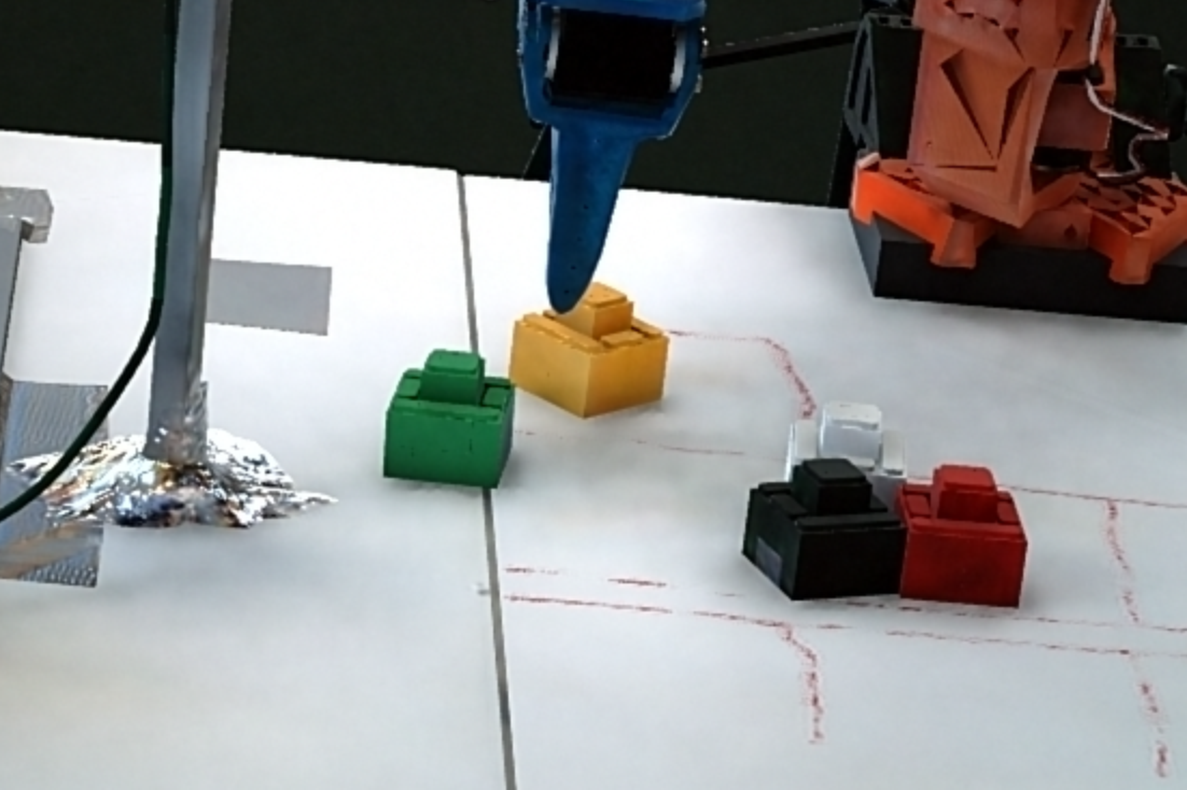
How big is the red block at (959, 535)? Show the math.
Physical size ≈ 3.7 cm
Endpoints: (954, 602), (965, 465)
Size in the image = √((965 - 954)² + (602 - 465)²) = 137 px
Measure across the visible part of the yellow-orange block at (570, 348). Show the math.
Physical size ≈ 4.5 cm
Endpoints: (512, 341), (667, 360)
Size in the image = √((667 - 512)² + (360 - 341)²) = 156 px
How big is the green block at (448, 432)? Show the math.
Physical size ≈ 3.7 cm
Endpoints: (443, 483), (457, 351)
Size in the image = √((457 - 443)² + (483 - 351)²) = 133 px
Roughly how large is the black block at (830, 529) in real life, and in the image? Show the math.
Physical size ≈ 4.5 cm
Endpoints: (745, 529), (906, 529)
Size in the image = 906 - 745 = 161 px
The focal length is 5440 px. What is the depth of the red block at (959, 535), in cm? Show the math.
Depth = focal length · physical size / size in the image = 5440 · 3.7 / 137 = 146.9 cm
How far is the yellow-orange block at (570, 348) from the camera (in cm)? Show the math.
Depth = focal length · physical size / size in the image = 5440 · 4.5 / 156 = 156.9 cm
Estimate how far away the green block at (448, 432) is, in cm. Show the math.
Depth = focal length · physical size / size in the image = 5440 · 3.7 / 133 = 151.3 cm
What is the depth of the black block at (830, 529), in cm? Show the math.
Depth = focal length · physical size / size in the image = 5440 · 4.5 / 161 = 152.0 cm
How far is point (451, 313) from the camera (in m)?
1.623
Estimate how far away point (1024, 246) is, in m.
1.675
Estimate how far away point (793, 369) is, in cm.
160.6
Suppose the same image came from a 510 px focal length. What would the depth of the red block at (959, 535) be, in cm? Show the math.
Depth = focal length · physical size / size in the image = 510 · 3.7 / 137 = 13.8 cm
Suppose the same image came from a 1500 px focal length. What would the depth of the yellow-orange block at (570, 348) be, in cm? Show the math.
Depth = focal length · physical size / size in the image = 1500 · 4.5 / 156 = 43.3 cm
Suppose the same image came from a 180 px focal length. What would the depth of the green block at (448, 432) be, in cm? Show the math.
Depth = focal length · physical size / size in the image = 180 · 3.7 / 133 = 5.0 cm
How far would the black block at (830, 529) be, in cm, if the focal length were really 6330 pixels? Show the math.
Depth = focal length · physical size / size in the image = 6330 · 4.5 / 161 = 176.9 cm
